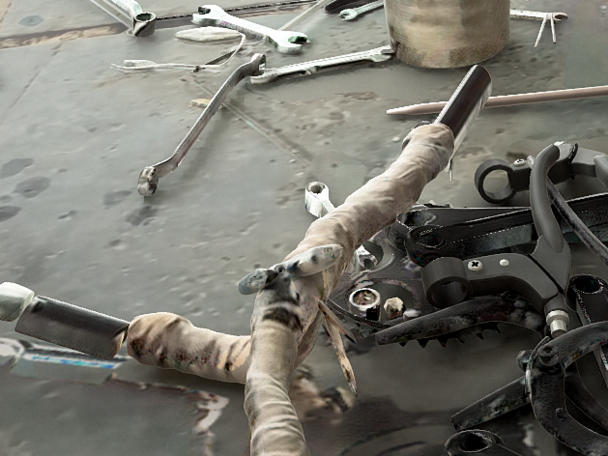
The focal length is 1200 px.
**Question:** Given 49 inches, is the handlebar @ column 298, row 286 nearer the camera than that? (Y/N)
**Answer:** Y

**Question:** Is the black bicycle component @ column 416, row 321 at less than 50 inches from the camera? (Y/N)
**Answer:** Y

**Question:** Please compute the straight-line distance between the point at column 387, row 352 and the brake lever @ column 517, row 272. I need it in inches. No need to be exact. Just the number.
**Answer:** 4

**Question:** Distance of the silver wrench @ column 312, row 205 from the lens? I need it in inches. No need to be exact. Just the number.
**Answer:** 35

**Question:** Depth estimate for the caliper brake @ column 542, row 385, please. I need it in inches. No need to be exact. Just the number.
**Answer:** 27

